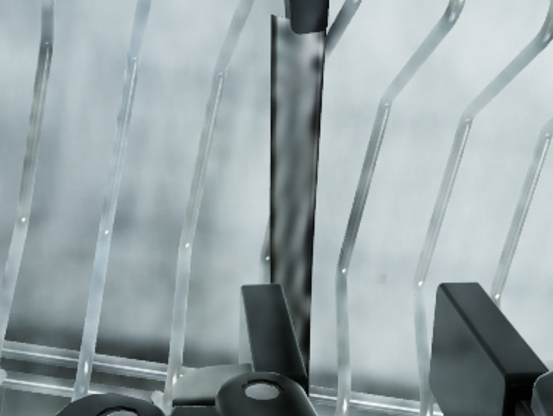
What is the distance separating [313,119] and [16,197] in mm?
100

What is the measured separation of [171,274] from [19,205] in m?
0.060

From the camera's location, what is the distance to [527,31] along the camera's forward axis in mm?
298

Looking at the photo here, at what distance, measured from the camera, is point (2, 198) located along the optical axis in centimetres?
29.3

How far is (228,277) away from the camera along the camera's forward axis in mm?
310

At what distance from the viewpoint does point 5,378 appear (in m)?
0.281

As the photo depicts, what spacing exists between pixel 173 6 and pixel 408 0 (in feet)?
0.227

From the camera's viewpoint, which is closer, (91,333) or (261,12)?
(91,333)

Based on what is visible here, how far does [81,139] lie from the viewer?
0.953 ft

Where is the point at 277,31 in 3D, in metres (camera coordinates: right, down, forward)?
(0.000, -0.044, 0.244)

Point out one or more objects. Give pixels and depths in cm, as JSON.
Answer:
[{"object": "metal utensil", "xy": [296, 57], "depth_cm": 24.6}]

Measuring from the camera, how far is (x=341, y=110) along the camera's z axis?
0.978 ft

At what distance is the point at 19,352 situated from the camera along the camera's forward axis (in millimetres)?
283

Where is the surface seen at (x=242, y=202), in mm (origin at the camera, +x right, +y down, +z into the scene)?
(-11, -2, 303)

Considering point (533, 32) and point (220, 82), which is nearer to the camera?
point (220, 82)

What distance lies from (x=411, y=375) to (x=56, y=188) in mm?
134

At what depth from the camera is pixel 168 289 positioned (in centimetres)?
30.9
